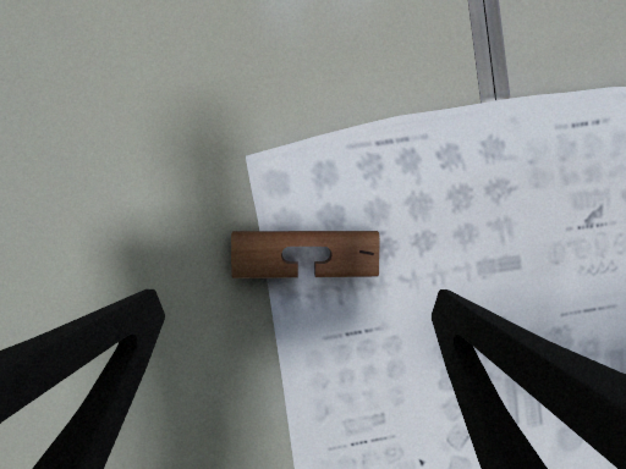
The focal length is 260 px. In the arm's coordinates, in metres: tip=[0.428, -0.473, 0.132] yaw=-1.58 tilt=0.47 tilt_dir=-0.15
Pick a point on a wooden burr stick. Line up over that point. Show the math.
Wooden burr stick: pixel (254, 260)
Going straight down, the gripper lands at: (296, 270)
Gap right in the picture ≈ -0.024 m
Gap up in the picture ≈ 0.006 m
Picture right, in the arm's axes = (cos(yaw), sin(yaw)) = (cos(-1.58), sin(-1.58)) = (-0.009, -1.000)
Picture up, in the arm's axes = (-sin(yaw), cos(yaw)) = (1.000, -0.009)
Move = gap right × picture right + gap up × picture up = -0.024 × (-0.009, -1.000) + 0.006 × (1.000, -0.009) = (0.006, 0.024) m
Target = tip + move = (0.428, -0.473) + (0.006, 0.024) = (0.434, -0.449) m
Distance to move = √(0.006² + 0.024²) = 0.025 m
Lined up to begin with (within 0.02 m)? 0.025 ≥ 0.02, so no
